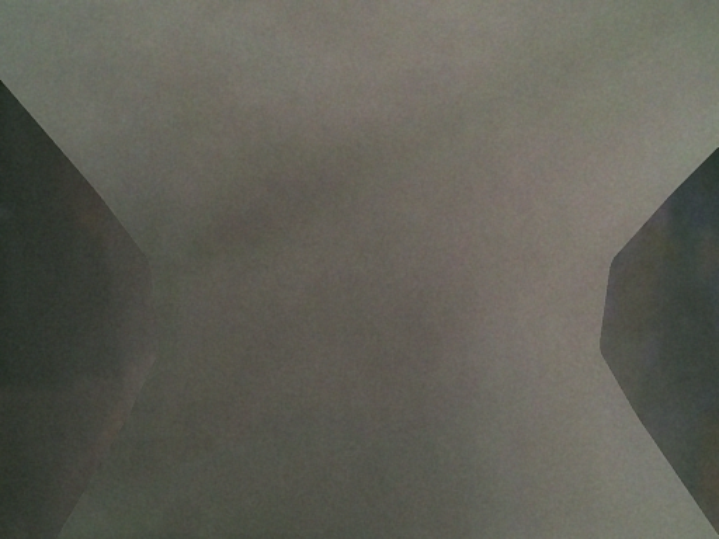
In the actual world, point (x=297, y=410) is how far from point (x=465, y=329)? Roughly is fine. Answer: 4 cm or so.
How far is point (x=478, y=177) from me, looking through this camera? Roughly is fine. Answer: Roughly 15 cm.
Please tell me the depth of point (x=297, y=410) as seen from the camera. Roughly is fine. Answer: 16 cm or so.
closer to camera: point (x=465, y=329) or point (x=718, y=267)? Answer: Point (x=718, y=267) is closer to the camera.
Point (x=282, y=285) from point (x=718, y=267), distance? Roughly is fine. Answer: The distance is about 11 cm.
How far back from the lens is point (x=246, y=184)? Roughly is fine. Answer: It's 17 cm away.
